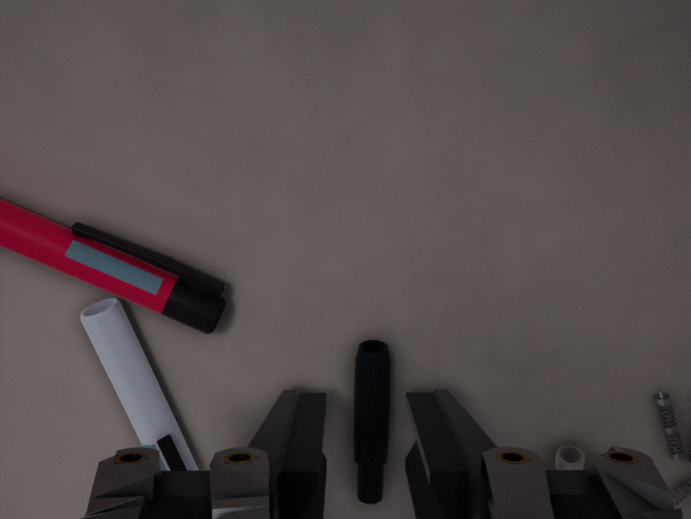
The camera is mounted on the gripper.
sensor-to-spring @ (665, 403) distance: 0.195 metres.
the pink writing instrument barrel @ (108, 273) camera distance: 0.171 metres.
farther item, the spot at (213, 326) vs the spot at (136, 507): The spot at (213, 326).
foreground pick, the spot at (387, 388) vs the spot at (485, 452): The spot at (485, 452).
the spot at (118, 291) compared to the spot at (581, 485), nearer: The spot at (581, 485).
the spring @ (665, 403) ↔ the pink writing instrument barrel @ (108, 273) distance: 0.157 metres.
